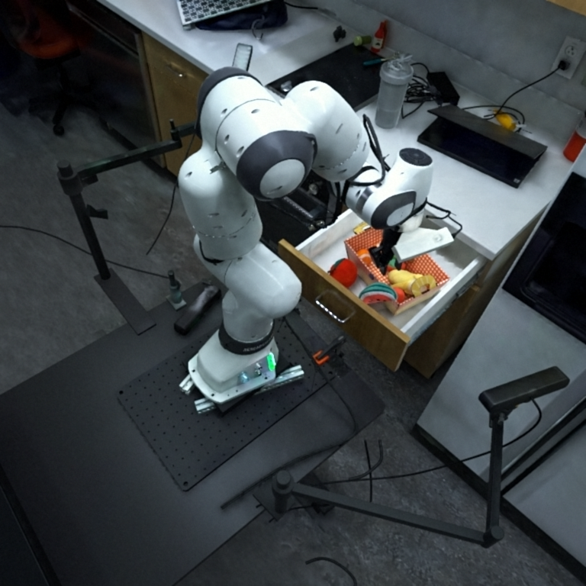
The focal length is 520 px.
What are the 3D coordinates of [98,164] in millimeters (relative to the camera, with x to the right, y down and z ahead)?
(-447, -296, 1200)

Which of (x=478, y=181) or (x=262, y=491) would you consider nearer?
(x=262, y=491)

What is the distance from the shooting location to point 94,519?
1096mm

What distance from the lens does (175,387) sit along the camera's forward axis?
4.172 ft

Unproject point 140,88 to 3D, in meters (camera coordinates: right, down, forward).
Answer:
(-0.694, -0.930, 2.376)

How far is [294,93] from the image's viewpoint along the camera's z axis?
75.8cm

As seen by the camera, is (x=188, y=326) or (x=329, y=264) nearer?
(x=188, y=326)

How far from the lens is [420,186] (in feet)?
3.434

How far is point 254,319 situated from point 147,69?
1684 mm

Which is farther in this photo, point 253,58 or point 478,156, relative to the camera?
point 253,58

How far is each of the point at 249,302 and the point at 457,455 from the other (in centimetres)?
121.7

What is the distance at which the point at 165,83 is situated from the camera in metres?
2.235

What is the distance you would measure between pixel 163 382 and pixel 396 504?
1052mm

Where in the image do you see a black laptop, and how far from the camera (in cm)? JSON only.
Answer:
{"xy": [449, 136], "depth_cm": 169.0}

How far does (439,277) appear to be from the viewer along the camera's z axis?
1459 millimetres

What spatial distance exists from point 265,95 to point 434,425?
4.709 feet

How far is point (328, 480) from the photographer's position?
75.06 inches

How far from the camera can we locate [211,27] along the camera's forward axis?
80.64 inches
